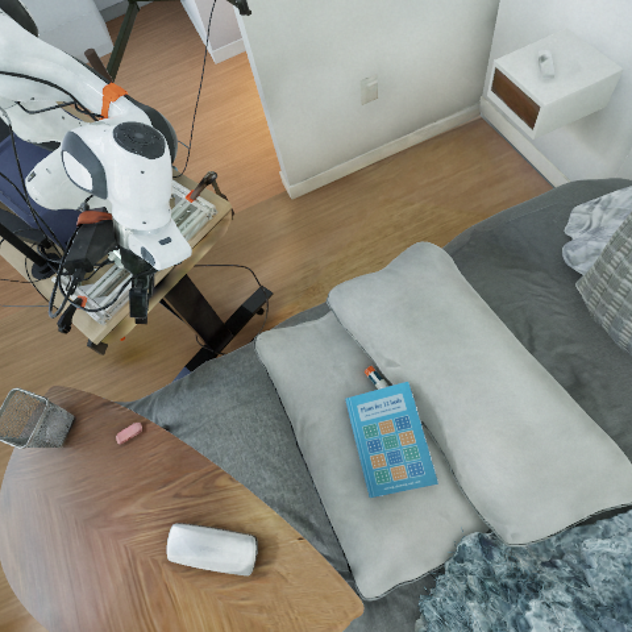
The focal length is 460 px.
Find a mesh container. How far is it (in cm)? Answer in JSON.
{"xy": [62, 427], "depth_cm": 92.3}
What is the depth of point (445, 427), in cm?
108.3
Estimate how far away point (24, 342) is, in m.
2.345
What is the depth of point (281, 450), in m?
1.342
